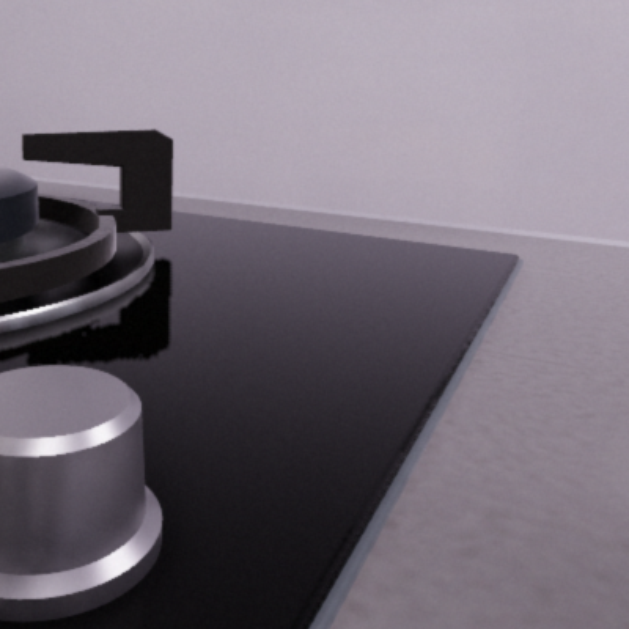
| deeper object, the hob knob near x=76, y=519 vs the surface at x=340, y=570 | surface at x=340, y=570 |
| the surface at x=252, y=310 depth value (millimeters) | 270 |
| the surface at x=123, y=32 to the surface at x=239, y=463 dist (millimeters) | 504 |
| distance camera to the surface at x=123, y=32 (millimeters) | 575 |
